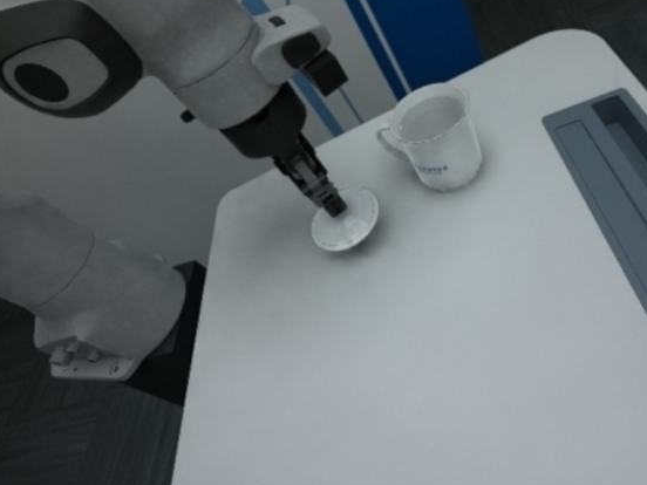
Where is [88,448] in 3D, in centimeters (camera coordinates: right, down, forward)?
(-76.9, 67.7, 165.7)

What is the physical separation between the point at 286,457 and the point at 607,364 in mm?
303

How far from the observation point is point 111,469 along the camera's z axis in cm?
155.9

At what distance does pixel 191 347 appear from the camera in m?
0.647

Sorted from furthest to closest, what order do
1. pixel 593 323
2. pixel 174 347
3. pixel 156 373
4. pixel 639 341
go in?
1. pixel 156 373
2. pixel 174 347
3. pixel 593 323
4. pixel 639 341

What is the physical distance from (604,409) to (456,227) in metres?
0.224

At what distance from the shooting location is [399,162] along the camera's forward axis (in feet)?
1.966

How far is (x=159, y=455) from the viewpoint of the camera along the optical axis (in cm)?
149.6

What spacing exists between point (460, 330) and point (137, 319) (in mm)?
402

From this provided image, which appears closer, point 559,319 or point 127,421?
point 559,319

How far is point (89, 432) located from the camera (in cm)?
169.3

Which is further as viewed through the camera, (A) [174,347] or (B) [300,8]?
(A) [174,347]

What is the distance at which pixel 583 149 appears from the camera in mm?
474

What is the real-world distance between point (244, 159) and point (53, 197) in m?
0.530

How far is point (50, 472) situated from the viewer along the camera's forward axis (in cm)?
168.0

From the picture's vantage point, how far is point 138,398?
1.667m

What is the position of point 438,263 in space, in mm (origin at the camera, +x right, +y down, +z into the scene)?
(127, 22, 488)
